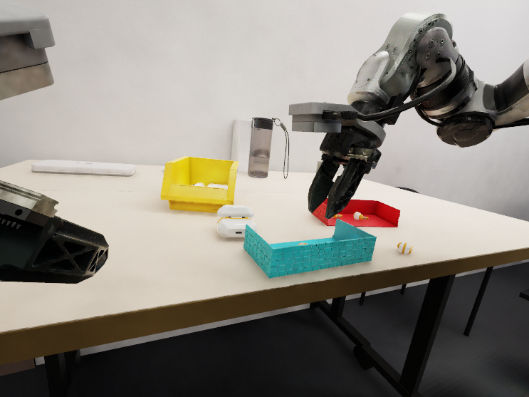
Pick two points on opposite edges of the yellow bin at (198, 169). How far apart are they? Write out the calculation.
Physical span ≈ 12.0 cm
Edges: (162, 181), (234, 188)
Span in pixels = sqrt((234 - 162)^2 + (188 - 181)^2) = 72 px
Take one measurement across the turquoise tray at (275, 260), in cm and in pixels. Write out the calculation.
Physical span ≈ 15.7 cm
Edges: (247, 252), (375, 243)
Span in pixels = sqrt((375 - 247)^2 + (252 - 243)^2) = 128 px
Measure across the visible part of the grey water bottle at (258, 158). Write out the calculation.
Physical span ≈ 15.8 cm
Edges: (257, 178), (262, 129)
Span in pixels = sqrt((262 - 257)^2 + (178 - 129)^2) = 49 px
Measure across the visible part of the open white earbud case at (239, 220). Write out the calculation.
Physical span ≈ 5.0 cm
Edges: (217, 220), (253, 220)
Span in pixels = 253 - 217 = 36 px
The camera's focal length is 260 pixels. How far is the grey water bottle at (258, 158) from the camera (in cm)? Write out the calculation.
Depth = focal length * physical span / span in pixels = 260 * 15.8 / 49 = 83.8 cm
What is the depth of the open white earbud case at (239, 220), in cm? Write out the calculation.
Depth = focal length * physical span / span in pixels = 260 * 5.0 / 36 = 36.1 cm
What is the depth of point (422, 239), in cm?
43.7
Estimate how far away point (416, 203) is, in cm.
73.9
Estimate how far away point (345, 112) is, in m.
0.239
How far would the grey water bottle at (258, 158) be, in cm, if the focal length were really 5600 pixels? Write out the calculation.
Depth = focal length * physical span / span in pixels = 5600 * 15.8 / 49 = 1805.7 cm
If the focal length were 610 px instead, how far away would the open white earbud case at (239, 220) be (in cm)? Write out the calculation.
Depth = focal length * physical span / span in pixels = 610 * 5.0 / 36 = 84.7 cm
